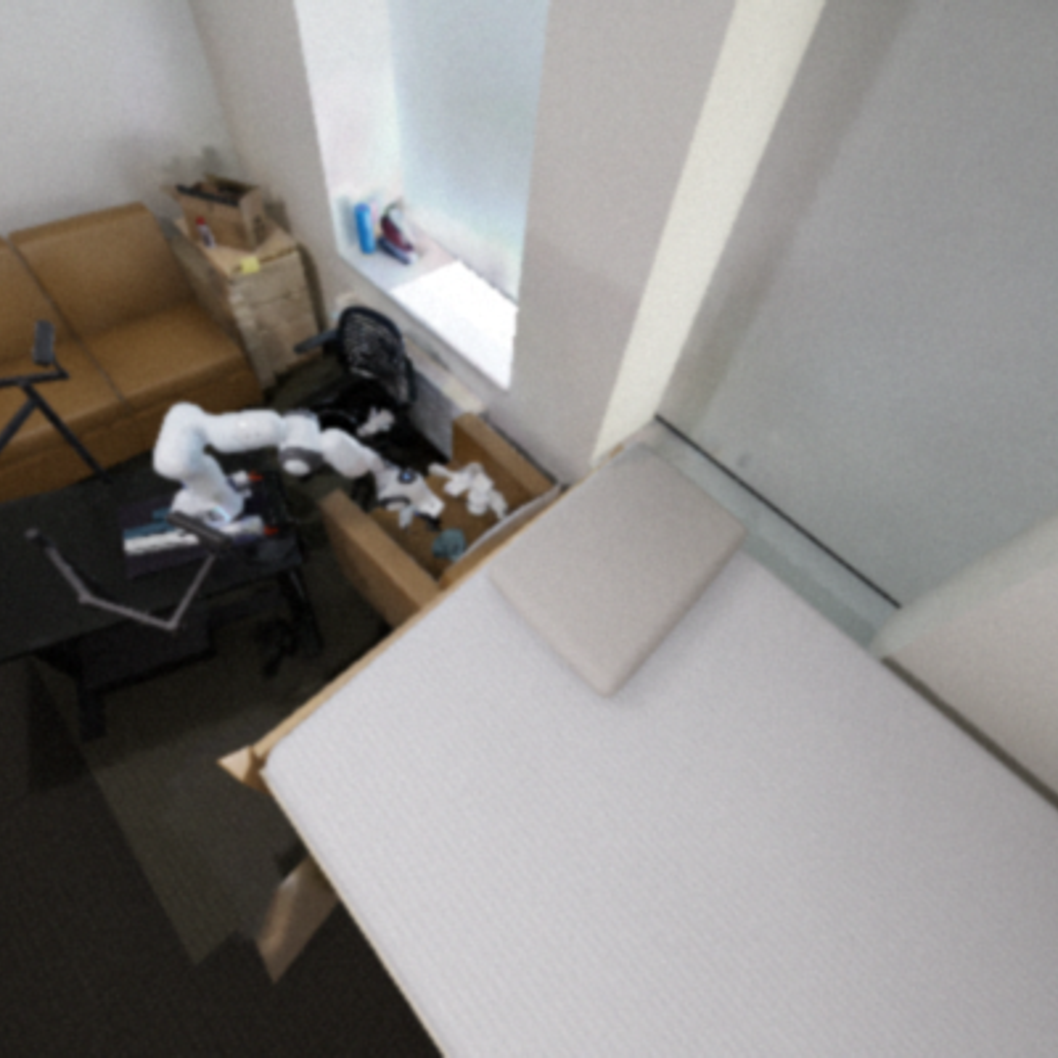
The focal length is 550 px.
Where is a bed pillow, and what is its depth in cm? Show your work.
Position in the image: (609, 585)
Opposite edges: (560, 500), (682, 621)
Apparent size = sqrt((682 - 560)**2 + (621 - 500)**2) = 172 px
Real size ~ 45.8 cm
Distance from the camera = focal length * real size / apparent size = 550 * 45.8 / 172 = 146.5 cm
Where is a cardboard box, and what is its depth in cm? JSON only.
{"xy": [242, 207], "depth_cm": 264.1}
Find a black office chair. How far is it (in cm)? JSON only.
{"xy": [342, 350], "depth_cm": 261.5}
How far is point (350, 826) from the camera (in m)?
1.12
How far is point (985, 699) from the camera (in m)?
1.53
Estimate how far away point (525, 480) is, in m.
2.29
